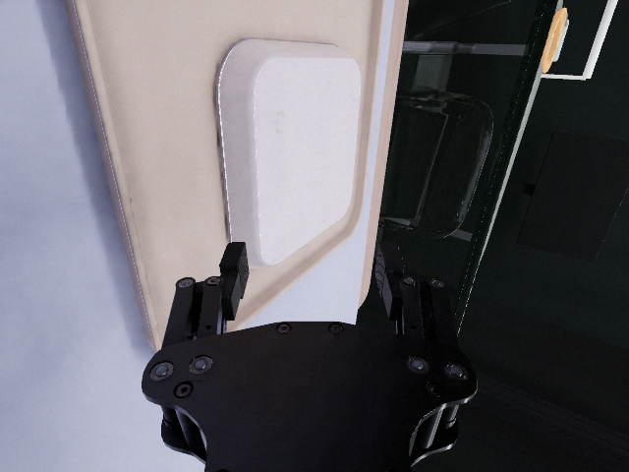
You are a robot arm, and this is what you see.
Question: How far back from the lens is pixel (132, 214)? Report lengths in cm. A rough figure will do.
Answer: ~15 centimeters

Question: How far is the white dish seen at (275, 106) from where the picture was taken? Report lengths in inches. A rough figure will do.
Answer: ~8 inches

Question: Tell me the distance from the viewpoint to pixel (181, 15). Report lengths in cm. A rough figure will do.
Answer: ~16 centimeters

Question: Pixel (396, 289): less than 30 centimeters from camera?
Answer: Yes

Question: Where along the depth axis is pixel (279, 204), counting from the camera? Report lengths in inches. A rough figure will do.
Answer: ~9 inches

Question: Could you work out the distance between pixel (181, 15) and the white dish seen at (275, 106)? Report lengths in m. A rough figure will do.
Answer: ~0.06 meters

